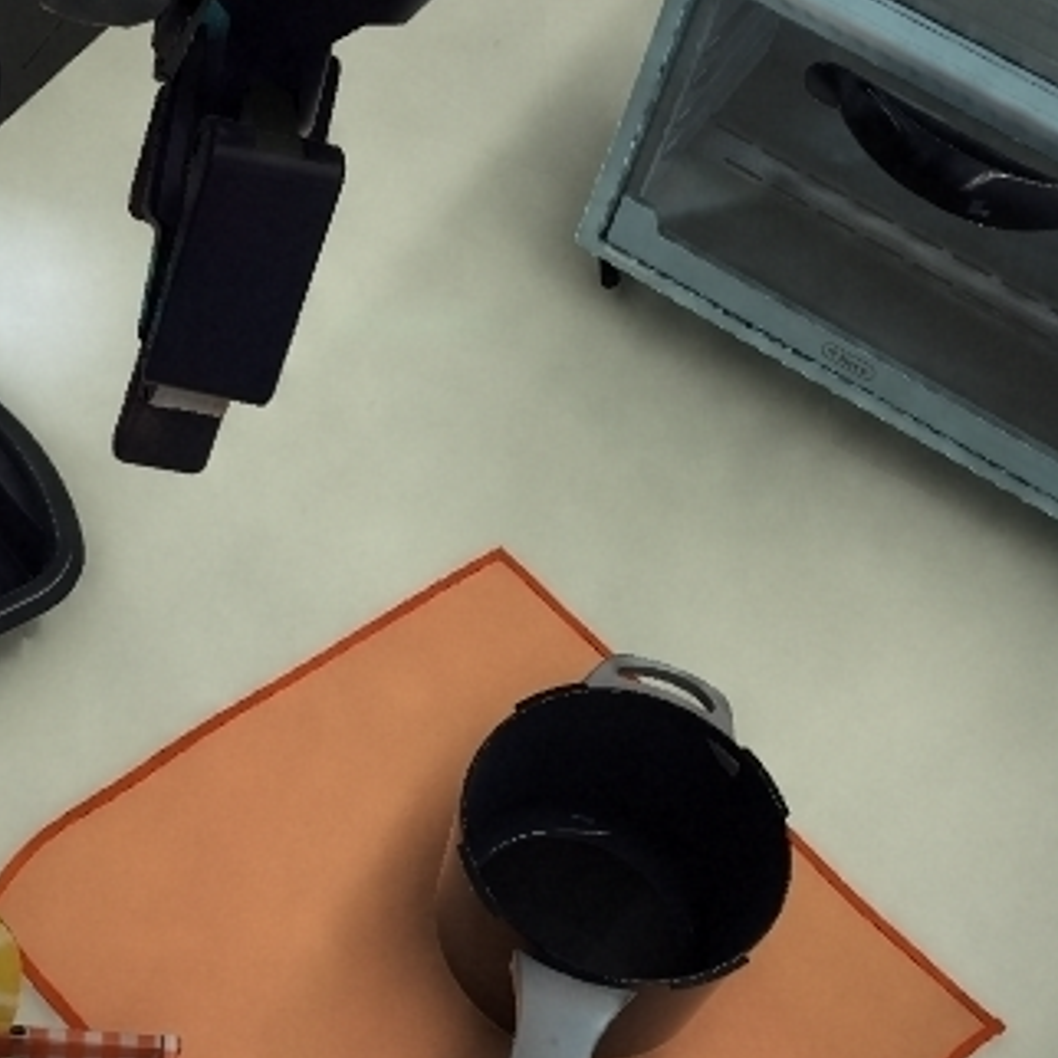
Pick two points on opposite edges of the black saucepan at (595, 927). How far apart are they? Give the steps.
Physical span: about 11.1 cm
Endpoints: (460, 802), (693, 1018)
Span in the image = sqrt((693 - 460)^2 + (1018 - 802)^2) = 318 px
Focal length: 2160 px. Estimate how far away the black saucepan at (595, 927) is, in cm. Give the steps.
Distance = focal length * physical span / span in the image = 2160 * 11.1 / 318 = 75.4 cm
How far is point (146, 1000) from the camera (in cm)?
75.5
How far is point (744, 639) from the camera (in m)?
0.907
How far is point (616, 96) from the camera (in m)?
1.115
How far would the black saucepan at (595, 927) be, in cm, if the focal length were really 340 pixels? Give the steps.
Distance = focal length * physical span / span in the image = 340 * 11.1 / 318 = 11.9 cm
